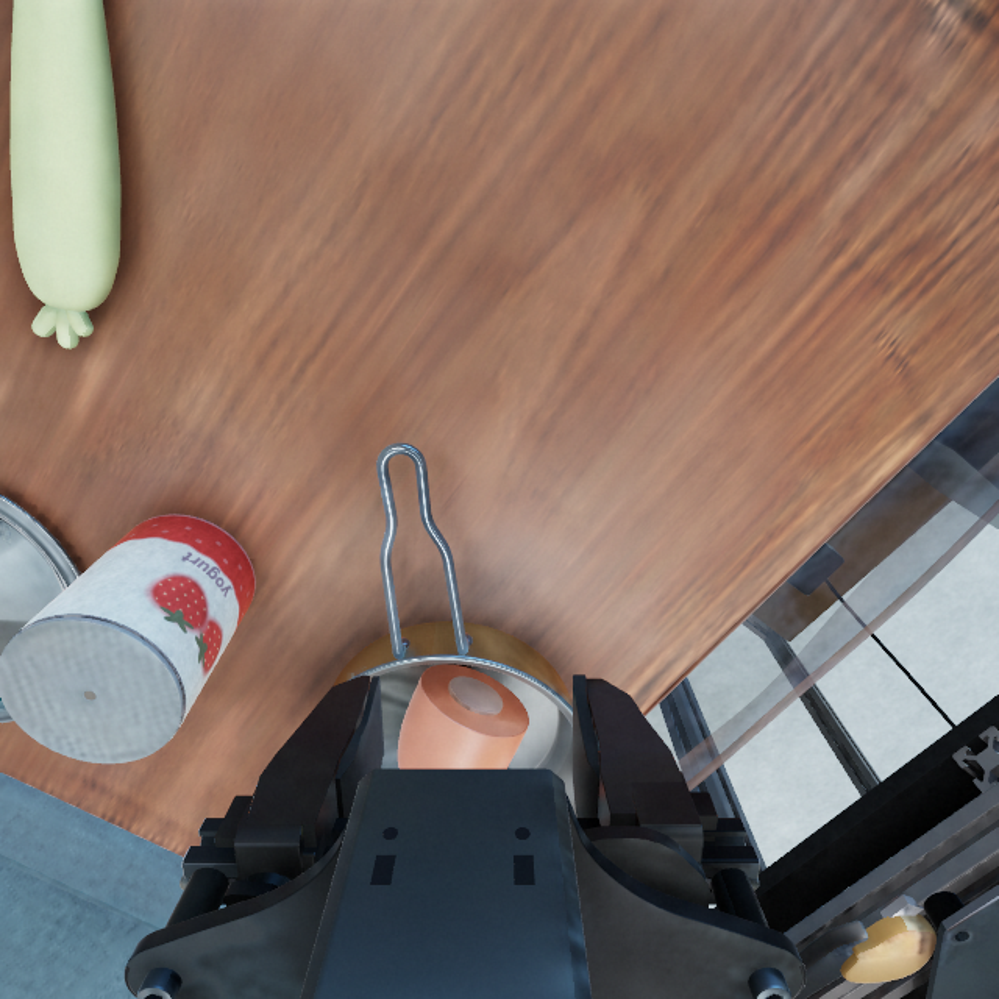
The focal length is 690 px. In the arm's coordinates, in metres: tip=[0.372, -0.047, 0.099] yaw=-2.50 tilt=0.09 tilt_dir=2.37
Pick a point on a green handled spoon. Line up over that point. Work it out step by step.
Green handled spoon: at (52, 72)
Where the gripper would land: (480, 576)
Offset right in the image ≈ -0.095 m
Offset up in the image ≈ 0.141 m
Image right, in the arm's axes = (cos(yaw), sin(yaw)) = (cos(-2.50), sin(-2.50)) = (-0.801, -0.598)
Image up, in the arm's axes = (-sin(yaw), cos(yaw)) = (0.598, -0.801)
Move = offset right × image right + offset up × image up = -0.095 × (-0.801, -0.598) + 0.141 × (0.598, -0.801) = (0.160, -0.056) m
Target = tip + move = (0.372, -0.047) + (0.160, -0.056) = (0.532, -0.103) m
Distance to move = √(0.160² + (-0.056)²) = 0.170 m
Lined up already (within 0.02 m)? 0.170 ≥ 0.02, so no
